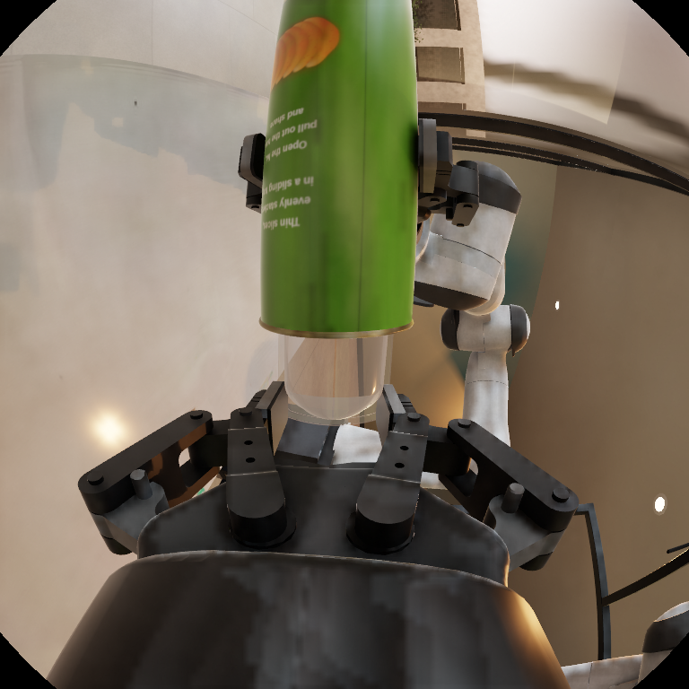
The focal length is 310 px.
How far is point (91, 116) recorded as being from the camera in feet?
0.36

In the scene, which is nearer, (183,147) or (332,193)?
(332,193)

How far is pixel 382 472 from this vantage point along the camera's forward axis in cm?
7.0

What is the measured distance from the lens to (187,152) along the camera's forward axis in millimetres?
211

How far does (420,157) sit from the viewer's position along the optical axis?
0.10m

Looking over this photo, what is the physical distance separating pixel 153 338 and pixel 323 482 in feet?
0.67

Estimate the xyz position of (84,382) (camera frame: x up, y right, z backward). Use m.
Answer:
(-0.025, -0.168, -0.150)

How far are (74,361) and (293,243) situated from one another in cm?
16.3

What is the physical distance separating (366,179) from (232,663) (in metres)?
0.11

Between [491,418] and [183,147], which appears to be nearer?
[183,147]

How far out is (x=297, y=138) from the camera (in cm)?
9.1

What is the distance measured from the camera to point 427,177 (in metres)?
0.11

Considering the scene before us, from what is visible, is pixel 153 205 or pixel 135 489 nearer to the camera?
pixel 135 489

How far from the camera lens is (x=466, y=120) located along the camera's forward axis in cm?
94.9

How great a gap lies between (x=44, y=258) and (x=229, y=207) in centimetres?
20.8

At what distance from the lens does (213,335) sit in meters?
0.29

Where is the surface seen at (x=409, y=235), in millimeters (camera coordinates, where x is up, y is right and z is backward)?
(41, 24, -109)

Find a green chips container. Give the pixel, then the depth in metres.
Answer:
(335,165), 0.091 metres
